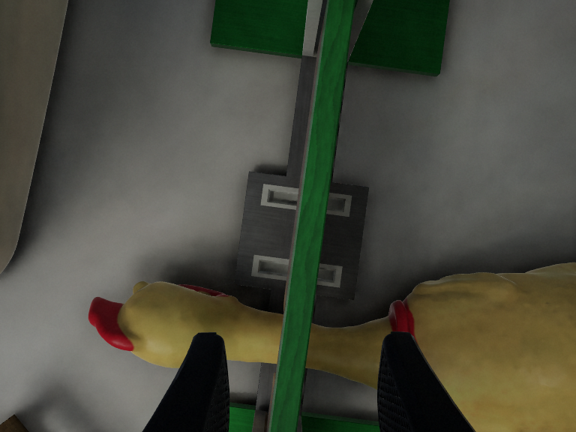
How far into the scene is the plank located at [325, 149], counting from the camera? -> ~212 mm
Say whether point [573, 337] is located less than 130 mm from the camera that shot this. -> no
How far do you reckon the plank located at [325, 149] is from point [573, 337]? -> ~144 mm
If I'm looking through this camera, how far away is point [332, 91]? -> ~212 mm
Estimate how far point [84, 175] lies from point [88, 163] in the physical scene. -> ~7 mm
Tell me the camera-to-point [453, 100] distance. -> ~319 mm
